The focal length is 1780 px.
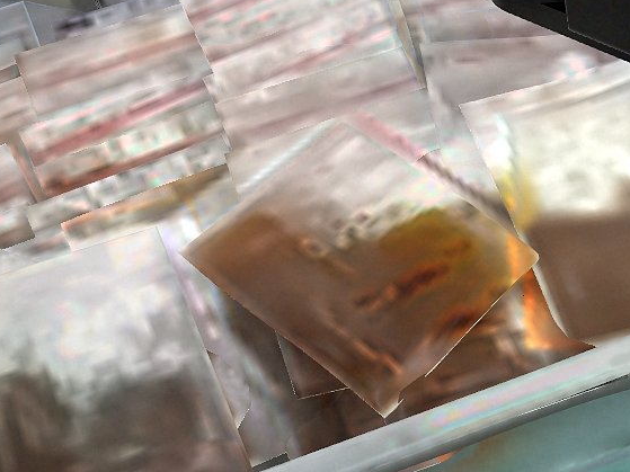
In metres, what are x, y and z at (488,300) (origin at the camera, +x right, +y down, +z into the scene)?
(0.054, 0.020, 0.556)

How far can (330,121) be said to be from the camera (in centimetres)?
61.2

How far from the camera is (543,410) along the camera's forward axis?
57.5cm

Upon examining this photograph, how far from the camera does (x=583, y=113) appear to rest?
587 millimetres

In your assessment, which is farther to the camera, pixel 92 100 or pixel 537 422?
pixel 92 100

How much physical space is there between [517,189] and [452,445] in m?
0.085

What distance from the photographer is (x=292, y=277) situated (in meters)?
0.565

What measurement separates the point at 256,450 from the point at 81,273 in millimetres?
80

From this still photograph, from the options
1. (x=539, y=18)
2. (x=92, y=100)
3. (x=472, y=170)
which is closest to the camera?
(x=539, y=18)

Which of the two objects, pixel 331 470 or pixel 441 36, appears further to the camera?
pixel 441 36

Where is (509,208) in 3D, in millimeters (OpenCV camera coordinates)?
(63, -9, 574)

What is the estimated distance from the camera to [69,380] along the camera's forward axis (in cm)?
54.9

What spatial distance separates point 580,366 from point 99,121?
201 millimetres

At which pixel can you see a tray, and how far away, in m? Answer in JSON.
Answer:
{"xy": [356, 461], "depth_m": 0.522}

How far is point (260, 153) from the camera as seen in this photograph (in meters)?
0.603

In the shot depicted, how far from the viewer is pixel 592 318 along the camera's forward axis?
554 millimetres

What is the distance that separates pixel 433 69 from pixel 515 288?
0.290ft

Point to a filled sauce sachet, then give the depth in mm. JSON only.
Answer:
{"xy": [400, 263], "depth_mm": 563}

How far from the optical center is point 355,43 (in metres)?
0.641
